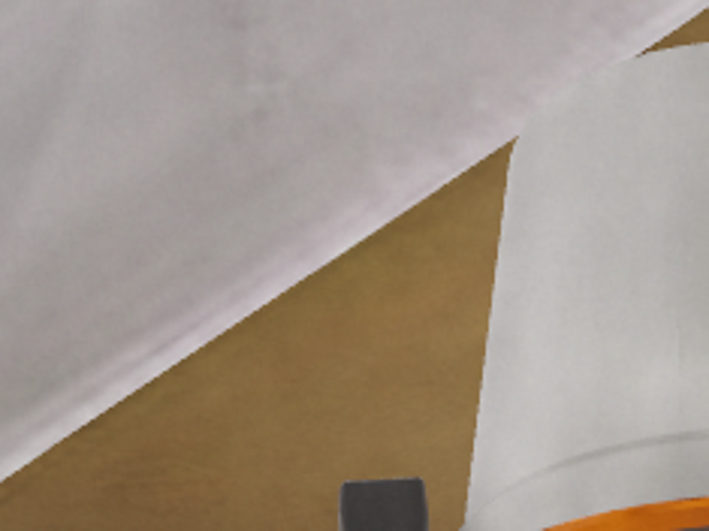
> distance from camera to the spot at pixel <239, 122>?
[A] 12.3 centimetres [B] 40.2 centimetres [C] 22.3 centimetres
B
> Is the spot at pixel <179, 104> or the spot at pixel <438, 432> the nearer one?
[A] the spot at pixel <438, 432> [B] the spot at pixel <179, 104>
B
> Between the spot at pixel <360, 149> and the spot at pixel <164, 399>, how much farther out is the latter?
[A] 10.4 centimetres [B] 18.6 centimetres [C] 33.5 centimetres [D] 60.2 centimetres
A
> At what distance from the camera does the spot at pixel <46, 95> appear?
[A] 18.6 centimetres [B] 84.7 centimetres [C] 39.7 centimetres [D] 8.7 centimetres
C
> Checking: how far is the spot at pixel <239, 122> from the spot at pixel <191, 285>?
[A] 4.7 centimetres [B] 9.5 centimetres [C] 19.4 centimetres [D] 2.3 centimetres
A
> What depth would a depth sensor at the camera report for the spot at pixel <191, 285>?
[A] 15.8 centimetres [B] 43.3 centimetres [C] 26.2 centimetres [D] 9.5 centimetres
B
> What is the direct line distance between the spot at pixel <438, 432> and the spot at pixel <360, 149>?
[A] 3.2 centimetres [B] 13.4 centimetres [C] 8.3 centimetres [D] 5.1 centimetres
B
